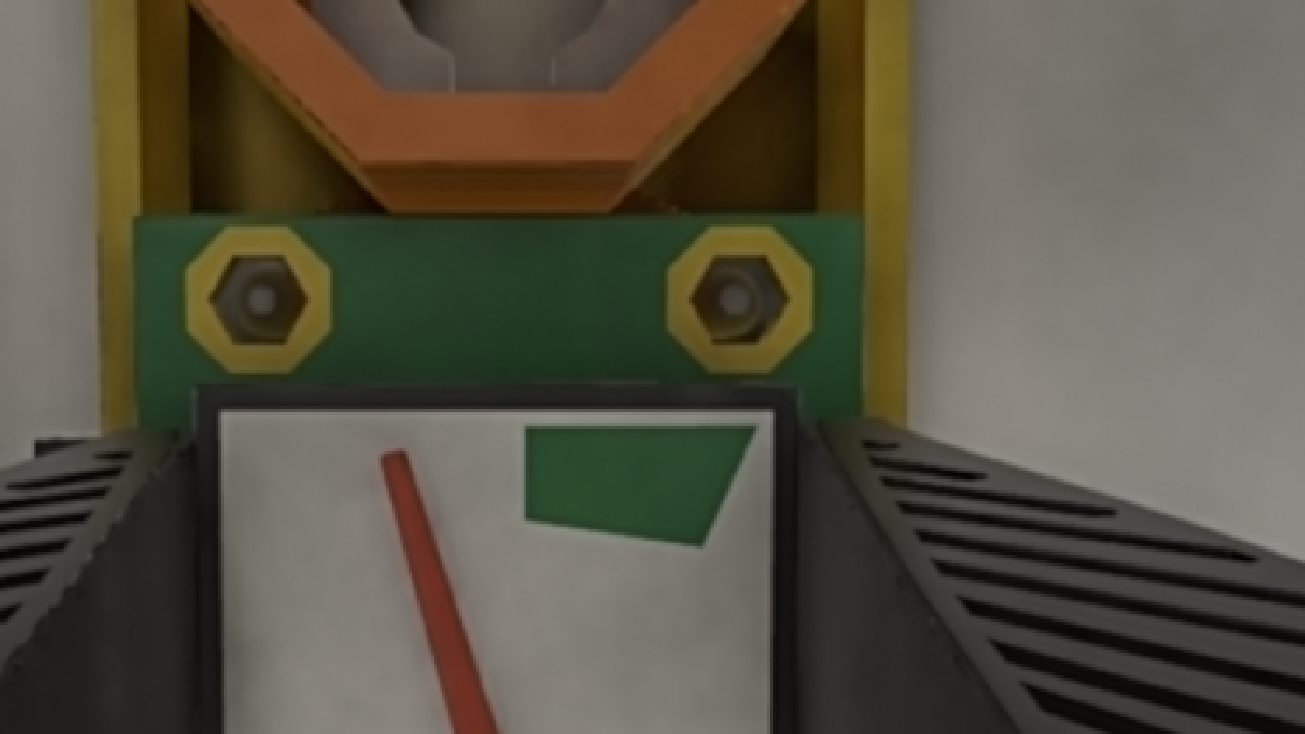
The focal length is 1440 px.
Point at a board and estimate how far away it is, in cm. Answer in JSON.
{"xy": [387, 698], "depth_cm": 10.6}
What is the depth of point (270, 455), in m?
0.10
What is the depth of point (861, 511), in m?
0.09
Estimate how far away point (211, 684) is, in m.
0.11
